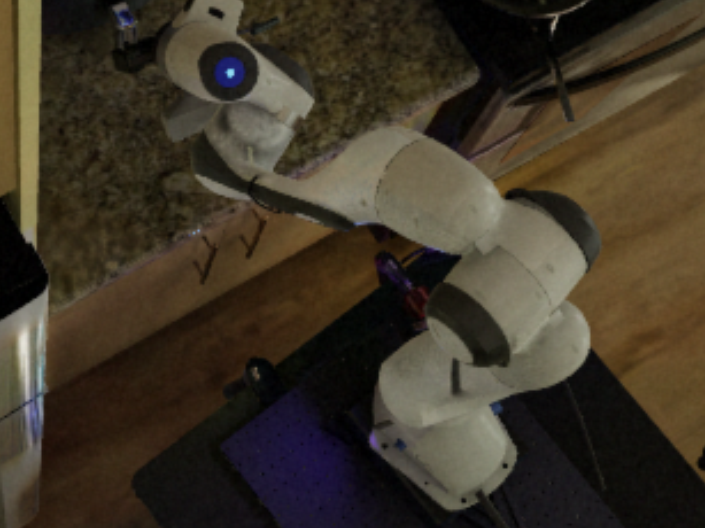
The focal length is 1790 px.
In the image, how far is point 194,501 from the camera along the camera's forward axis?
261.8 cm

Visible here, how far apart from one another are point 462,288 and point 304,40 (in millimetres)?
859

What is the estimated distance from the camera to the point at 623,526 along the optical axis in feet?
8.869

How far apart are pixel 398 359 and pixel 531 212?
36.3cm

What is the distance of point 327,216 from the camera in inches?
79.84

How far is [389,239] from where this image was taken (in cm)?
359.3

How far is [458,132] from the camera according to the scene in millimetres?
2961

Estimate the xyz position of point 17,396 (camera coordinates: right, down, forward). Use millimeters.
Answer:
(-390, 155, 2066)

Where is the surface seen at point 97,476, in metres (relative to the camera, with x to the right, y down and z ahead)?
(-0.480, 0.401, 3.368)

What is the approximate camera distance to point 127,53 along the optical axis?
2.259 m

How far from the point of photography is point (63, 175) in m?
2.567

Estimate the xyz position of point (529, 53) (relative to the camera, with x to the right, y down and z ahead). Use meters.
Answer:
(0.263, -0.314, 2.687)

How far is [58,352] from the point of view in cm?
298.6

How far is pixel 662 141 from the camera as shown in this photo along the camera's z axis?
375.2cm
